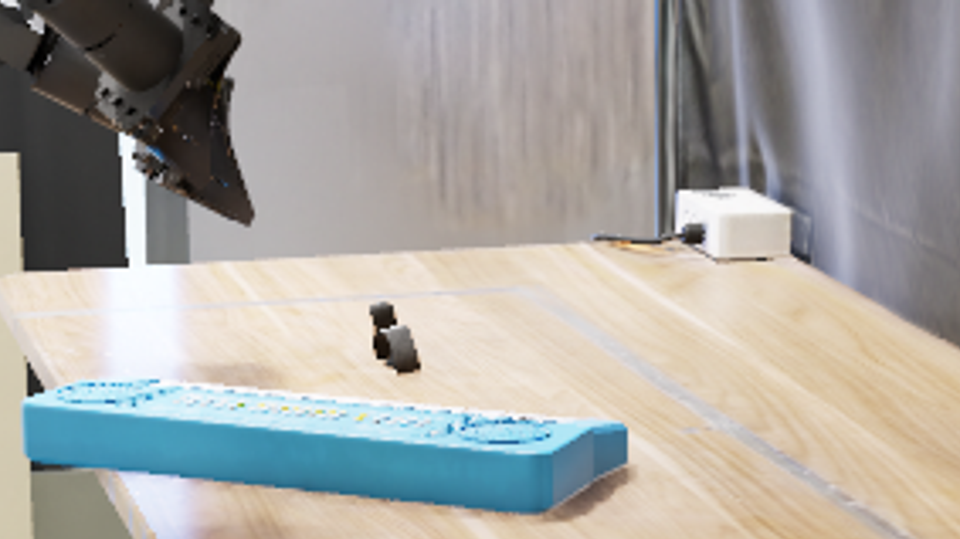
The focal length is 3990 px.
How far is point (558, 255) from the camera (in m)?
3.738
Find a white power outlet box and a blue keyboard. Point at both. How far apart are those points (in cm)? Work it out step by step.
White power outlet box: at (758, 225), depth ≈ 366.5 cm
Blue keyboard: at (205, 432), depth ≈ 287.3 cm
Gap in the image plane ≈ 57.8 cm
Depth gap = 366.5 − 287.3 = 79.2 cm
Distance = √(gap in the image plane² + depth gap²) = √(57.8² + 79.2²) = 98.0 cm
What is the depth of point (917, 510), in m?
2.725
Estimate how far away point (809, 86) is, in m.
3.662
